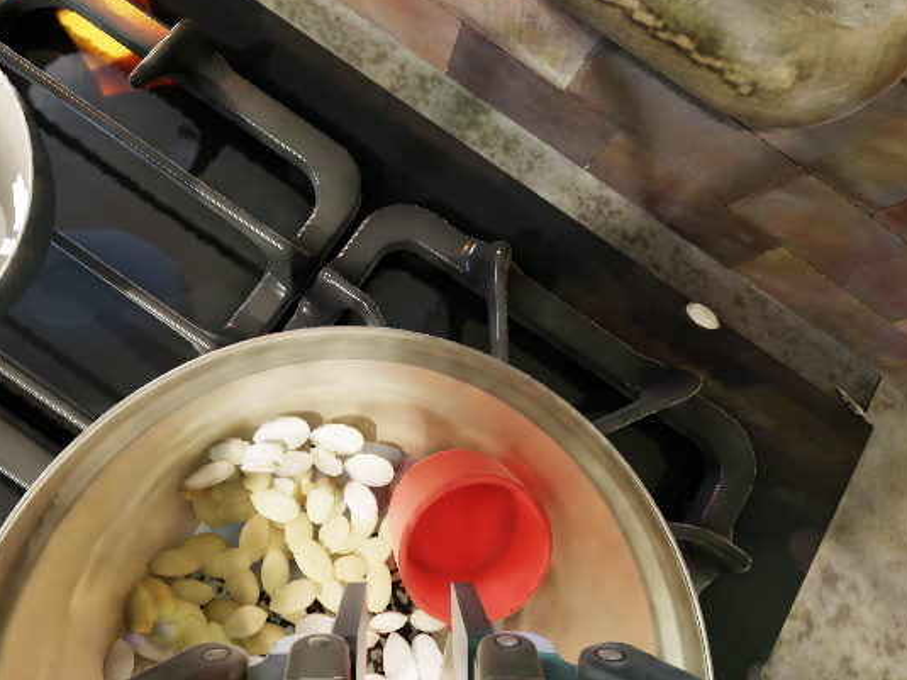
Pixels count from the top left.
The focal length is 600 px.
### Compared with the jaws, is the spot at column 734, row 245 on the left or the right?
Right.

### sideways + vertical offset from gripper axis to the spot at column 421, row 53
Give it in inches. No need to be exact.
0 inches right / 10 inches up.

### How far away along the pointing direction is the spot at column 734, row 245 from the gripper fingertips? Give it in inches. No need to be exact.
~6 inches.

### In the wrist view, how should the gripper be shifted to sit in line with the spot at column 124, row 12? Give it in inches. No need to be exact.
5 inches left / 10 inches up.

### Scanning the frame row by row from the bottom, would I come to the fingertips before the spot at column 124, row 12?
Yes.

